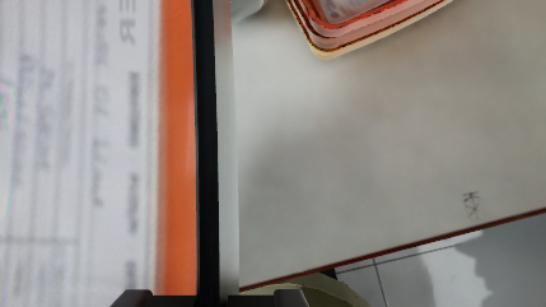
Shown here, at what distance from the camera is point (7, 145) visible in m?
0.101

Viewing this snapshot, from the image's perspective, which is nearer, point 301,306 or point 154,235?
point 301,306

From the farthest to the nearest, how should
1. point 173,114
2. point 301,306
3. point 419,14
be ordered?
point 419,14 → point 173,114 → point 301,306

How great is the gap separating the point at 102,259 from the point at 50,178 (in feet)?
0.081

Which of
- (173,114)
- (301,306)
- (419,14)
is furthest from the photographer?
(419,14)

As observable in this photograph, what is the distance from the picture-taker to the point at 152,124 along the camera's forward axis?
0.094m

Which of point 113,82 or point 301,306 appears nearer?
point 301,306

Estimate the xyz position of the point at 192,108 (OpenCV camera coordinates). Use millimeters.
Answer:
(-18, -10, 87)

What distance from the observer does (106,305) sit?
0.303 ft

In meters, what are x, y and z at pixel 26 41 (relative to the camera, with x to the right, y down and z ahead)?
(-0.066, -0.030, 0.104)

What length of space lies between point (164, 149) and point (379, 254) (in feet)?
1.175

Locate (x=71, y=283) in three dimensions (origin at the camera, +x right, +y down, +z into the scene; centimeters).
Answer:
(-4.9, 3.2, 9.4)

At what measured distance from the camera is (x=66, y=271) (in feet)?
0.310

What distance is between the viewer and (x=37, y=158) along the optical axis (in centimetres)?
9.9

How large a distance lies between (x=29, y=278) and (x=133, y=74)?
5.6 centimetres

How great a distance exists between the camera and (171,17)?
0.093 m

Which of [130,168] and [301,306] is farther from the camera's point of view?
[130,168]

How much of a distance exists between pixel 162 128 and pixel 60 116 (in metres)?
0.030

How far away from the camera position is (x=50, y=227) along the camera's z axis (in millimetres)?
97

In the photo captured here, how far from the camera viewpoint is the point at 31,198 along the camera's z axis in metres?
0.098

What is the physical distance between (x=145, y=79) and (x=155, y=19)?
14 mm

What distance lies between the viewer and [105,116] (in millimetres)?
97
